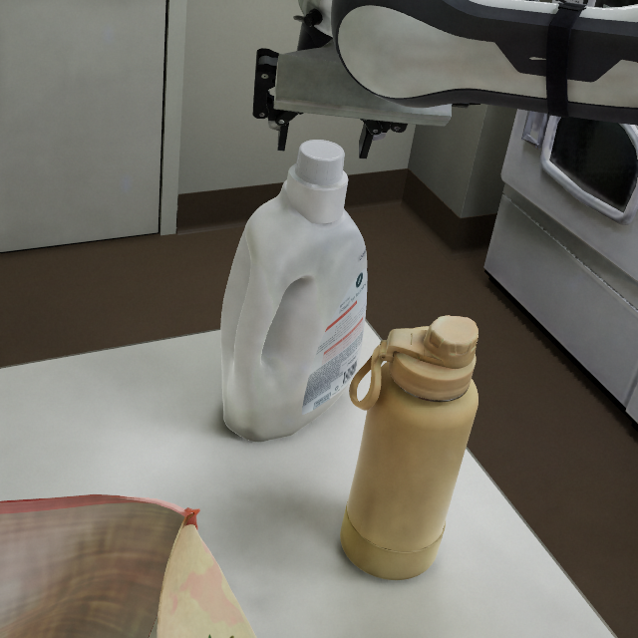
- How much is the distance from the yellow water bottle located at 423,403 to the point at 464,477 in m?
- approximately 0.261m
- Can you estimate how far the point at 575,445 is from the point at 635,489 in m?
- approximately 0.186m
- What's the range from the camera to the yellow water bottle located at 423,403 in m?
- approximately 0.800m
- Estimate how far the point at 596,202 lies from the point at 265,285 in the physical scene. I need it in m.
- approximately 1.747m
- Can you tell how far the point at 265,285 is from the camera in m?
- approximately 0.919m
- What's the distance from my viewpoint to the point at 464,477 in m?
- approximately 1.034m
